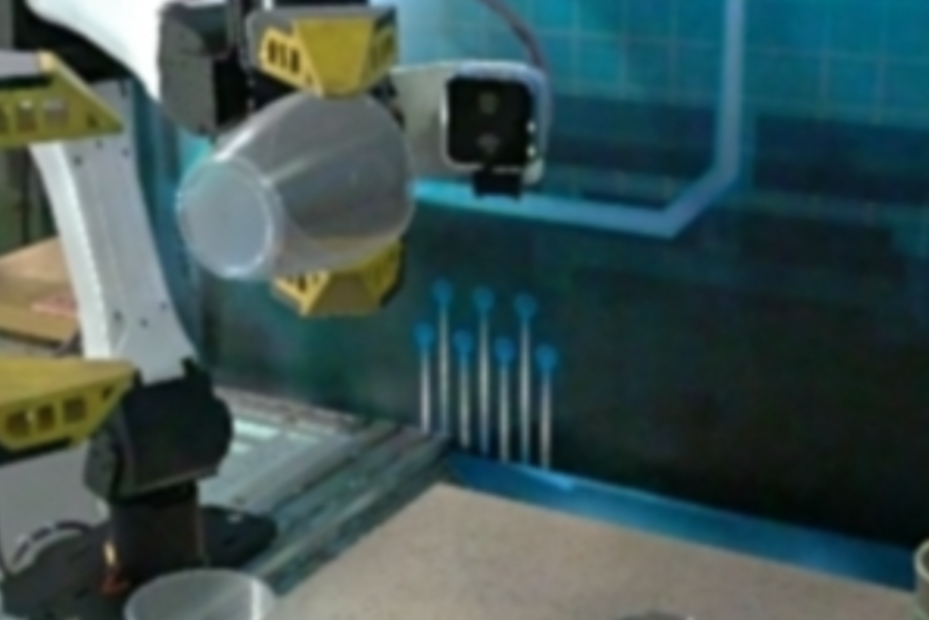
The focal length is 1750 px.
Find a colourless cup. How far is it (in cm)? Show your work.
Position in the image: (353, 204)
Opposite edges: (190, 246), (405, 139)
Size in pixels = sqrt((405 - 190)^2 + (246 - 139)^2) = 240 px
Real size: about 9.7 cm
Depth = focal length * real size / size in pixels = 1750 * 9.7 / 240 = 70.7 cm
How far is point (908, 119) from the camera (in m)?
1.137
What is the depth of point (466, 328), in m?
1.379
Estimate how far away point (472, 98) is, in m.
0.765
